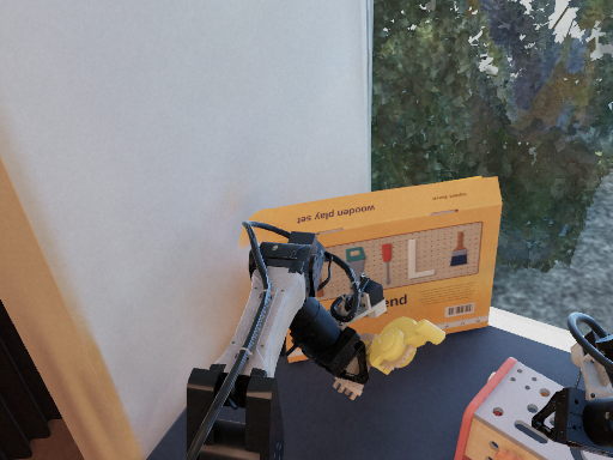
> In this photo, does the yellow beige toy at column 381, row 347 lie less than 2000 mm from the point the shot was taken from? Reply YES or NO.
YES
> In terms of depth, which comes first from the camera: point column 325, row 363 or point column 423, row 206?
Point column 325, row 363
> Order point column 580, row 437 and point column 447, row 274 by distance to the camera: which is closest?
Point column 580, row 437
